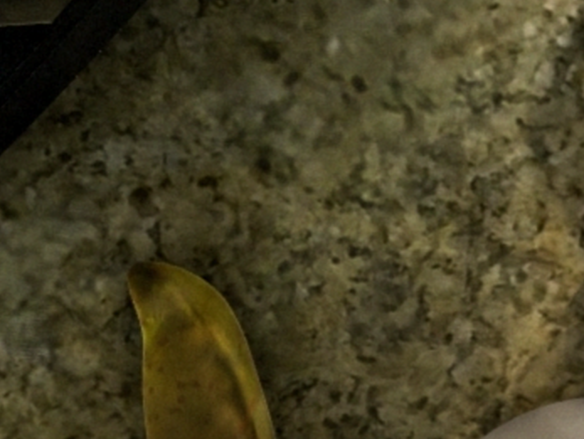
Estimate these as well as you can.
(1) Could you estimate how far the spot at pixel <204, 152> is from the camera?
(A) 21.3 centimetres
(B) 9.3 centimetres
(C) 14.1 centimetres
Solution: C
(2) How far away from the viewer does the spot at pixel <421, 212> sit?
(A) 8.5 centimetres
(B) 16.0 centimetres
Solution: B
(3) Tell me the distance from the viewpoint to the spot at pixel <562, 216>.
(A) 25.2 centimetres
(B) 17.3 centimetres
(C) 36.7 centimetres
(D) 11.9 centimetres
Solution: B
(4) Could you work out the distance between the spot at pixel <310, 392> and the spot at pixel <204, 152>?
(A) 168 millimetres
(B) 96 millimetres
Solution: B
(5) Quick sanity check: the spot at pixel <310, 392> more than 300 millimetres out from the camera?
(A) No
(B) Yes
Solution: A
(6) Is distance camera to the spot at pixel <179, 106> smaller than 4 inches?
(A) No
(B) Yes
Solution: A
